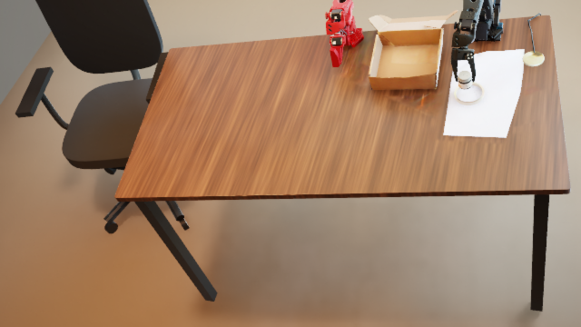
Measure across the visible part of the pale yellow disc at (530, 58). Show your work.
Actual size ≈ 6.7 cm
Edges: (522, 58), (544, 58)
Size in pixels = 544 − 522 = 22 px
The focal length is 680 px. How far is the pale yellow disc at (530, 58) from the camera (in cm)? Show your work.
Depth = focal length × actual size / size in pixels = 680 × 6.7 / 22 = 207.1 cm
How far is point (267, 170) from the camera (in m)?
2.16
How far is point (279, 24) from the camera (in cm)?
382.5
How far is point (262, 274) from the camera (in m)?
2.82
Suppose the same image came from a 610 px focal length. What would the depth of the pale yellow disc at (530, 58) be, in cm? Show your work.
Depth = focal length × actual size / size in pixels = 610 × 6.7 / 22 = 185.8 cm
